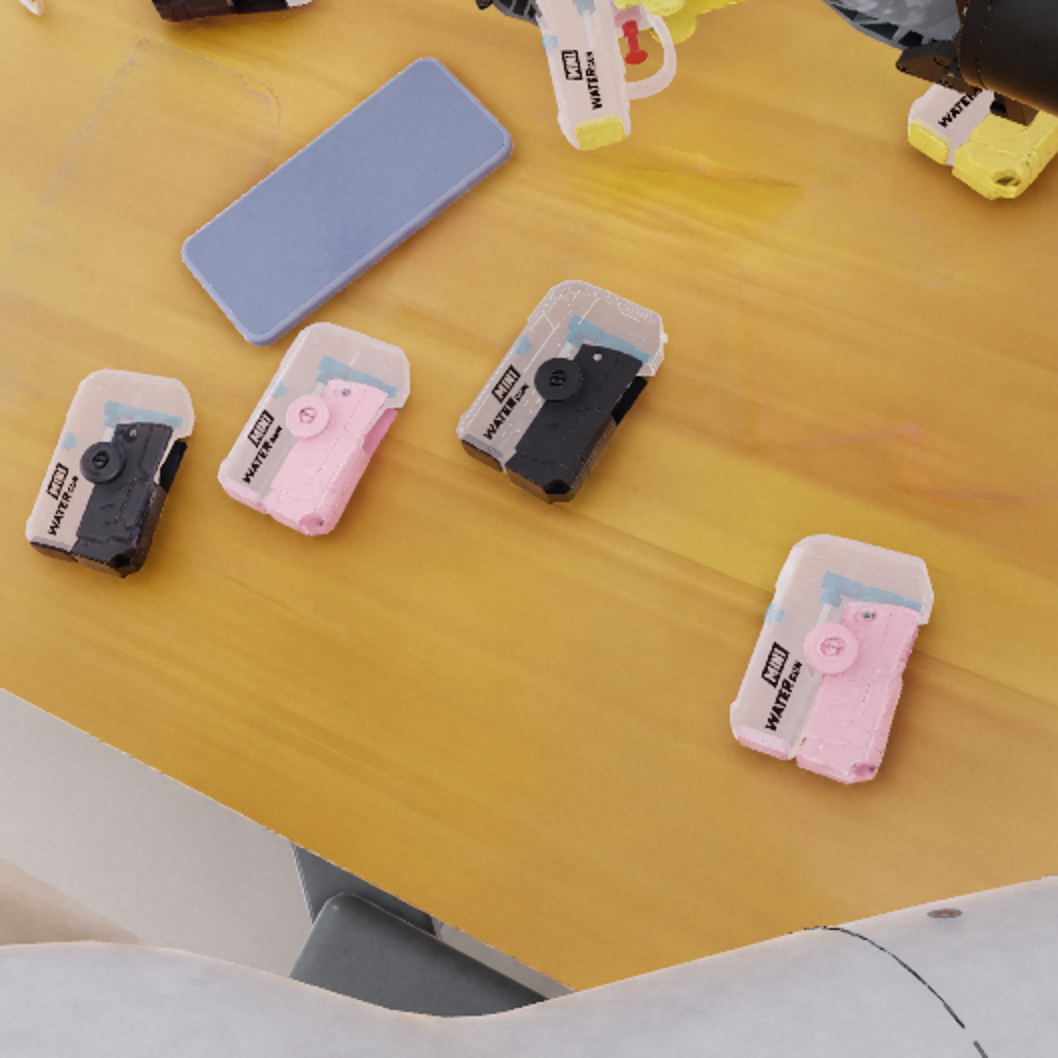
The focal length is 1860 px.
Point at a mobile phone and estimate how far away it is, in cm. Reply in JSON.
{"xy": [395, 195], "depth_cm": 89.4}
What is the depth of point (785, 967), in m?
0.306
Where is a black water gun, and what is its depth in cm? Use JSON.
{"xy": [121, 513], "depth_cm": 85.6}
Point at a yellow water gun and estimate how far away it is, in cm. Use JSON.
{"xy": [585, 13], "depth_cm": 82.7}
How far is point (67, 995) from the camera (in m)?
0.269
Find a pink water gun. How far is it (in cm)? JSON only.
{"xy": [325, 405], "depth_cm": 84.2}
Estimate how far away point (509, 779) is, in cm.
78.8
